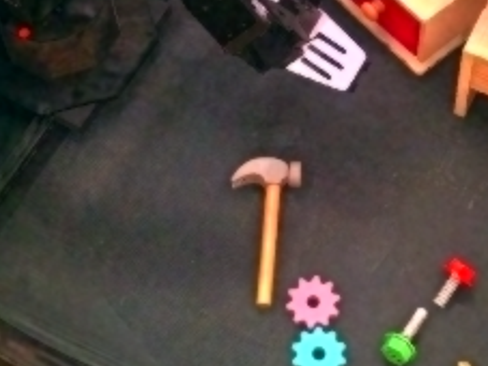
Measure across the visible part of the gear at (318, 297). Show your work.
Actual size ≈ 5.4 cm
Endpoints: (294, 322), (332, 284)
Apparent size = sqrt((332 - 294)^2 + (322 - 284)^2) = 54 px
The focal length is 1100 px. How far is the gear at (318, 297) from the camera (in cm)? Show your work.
Depth = focal length * actual size / apparent size = 1100 * 5.4 / 54 = 110.0 cm
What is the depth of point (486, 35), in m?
1.121
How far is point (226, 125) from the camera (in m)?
1.221
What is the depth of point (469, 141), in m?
1.198
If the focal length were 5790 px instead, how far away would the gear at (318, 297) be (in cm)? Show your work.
Depth = focal length * actual size / apparent size = 5790 * 5.4 / 54 = 579.0 cm
